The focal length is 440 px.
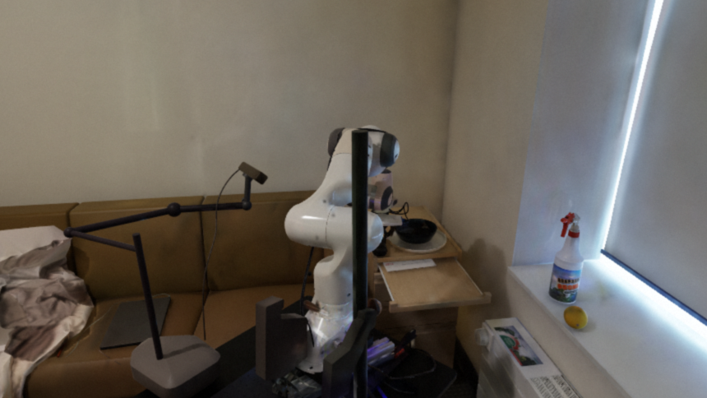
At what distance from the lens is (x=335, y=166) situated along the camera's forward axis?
114.9 centimetres

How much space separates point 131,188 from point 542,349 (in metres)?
1.95

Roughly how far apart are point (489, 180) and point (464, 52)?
64.0 centimetres

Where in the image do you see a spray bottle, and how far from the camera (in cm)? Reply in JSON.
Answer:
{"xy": [560, 282], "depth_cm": 142.0}

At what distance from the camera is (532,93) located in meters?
1.47

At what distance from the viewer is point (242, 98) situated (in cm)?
208.9

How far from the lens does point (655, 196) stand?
1.44m

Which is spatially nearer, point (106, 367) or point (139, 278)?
point (106, 367)

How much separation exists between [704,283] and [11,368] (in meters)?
2.32

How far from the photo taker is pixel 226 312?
6.447 ft

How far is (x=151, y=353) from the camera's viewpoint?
45.38 inches

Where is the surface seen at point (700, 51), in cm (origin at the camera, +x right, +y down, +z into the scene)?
(101.1, -43.1, 126.4)

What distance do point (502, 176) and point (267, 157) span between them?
1.14 metres

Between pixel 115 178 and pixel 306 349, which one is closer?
pixel 306 349

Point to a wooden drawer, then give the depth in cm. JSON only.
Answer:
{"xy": [452, 279], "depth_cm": 174.8}

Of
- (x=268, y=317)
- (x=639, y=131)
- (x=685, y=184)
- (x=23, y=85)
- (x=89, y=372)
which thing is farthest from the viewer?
(x=23, y=85)

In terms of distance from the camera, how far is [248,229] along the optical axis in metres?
2.11

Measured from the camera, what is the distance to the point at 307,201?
1.12 meters

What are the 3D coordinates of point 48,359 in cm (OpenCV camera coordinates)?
(-115.1, 60.5, 167.1)
